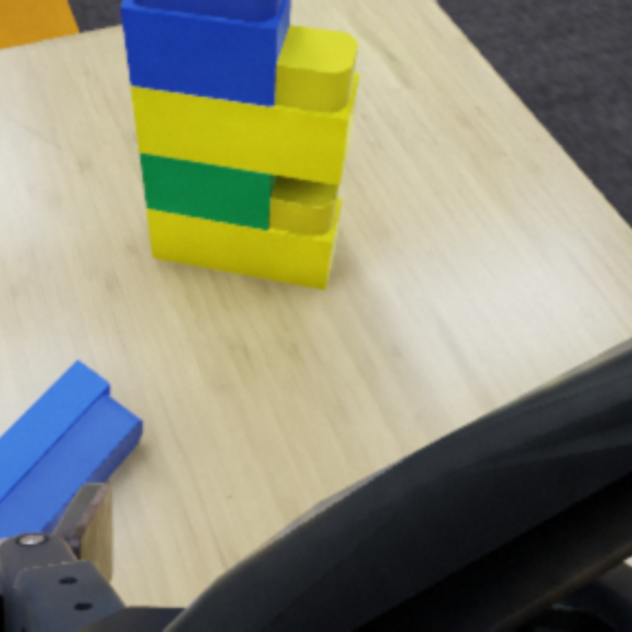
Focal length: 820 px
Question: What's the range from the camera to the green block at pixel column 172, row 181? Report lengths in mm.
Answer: about 393 mm

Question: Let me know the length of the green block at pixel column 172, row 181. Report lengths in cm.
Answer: about 6.3 cm

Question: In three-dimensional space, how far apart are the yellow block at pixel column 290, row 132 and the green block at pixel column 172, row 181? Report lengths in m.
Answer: about 0.069 m

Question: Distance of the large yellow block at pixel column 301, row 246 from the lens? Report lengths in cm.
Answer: about 40.8 cm

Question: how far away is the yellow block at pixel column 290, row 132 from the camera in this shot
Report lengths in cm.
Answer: about 35.2 cm

